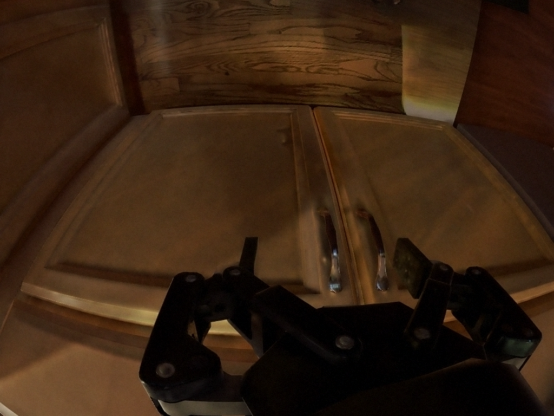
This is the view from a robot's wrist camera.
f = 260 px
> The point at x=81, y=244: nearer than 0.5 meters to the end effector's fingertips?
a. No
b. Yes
b
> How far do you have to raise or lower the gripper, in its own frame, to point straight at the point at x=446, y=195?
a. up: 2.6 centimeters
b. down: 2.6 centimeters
b
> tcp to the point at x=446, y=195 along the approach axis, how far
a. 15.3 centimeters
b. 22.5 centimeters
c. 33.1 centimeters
b
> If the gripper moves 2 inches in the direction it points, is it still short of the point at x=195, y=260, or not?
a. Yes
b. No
a
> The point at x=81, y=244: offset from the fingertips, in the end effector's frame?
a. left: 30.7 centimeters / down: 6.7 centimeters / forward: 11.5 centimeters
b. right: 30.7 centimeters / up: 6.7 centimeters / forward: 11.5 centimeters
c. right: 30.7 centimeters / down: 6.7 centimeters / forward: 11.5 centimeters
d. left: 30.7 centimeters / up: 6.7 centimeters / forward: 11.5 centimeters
a
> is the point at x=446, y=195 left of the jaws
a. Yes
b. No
b
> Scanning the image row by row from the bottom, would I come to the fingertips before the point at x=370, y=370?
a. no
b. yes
a
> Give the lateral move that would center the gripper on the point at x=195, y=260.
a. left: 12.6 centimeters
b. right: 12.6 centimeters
a
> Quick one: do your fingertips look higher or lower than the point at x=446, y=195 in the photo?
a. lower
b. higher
a
